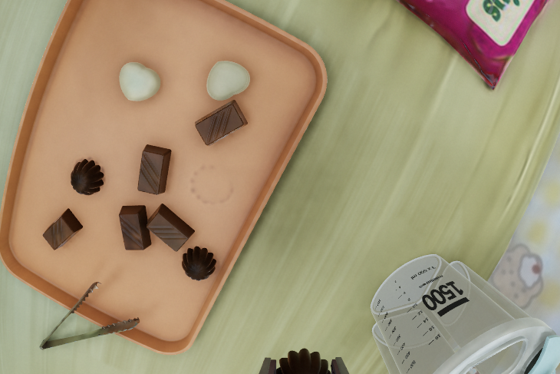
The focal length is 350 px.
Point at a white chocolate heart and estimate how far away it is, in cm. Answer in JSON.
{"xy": [219, 83], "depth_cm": 24.3}
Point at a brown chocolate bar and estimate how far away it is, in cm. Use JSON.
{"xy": [56, 232], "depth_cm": 25.1}
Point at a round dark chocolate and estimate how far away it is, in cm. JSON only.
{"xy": [291, 373], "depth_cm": 15.8}
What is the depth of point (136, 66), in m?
0.233
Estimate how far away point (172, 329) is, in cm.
30.3
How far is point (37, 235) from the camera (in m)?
0.264
